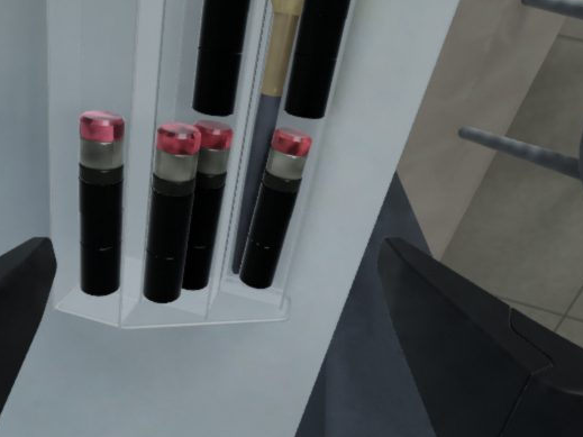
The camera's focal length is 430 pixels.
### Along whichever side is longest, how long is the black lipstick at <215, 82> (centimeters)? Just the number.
4.1

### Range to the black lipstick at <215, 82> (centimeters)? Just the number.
17.2

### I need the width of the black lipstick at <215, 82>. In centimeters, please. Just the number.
1.8

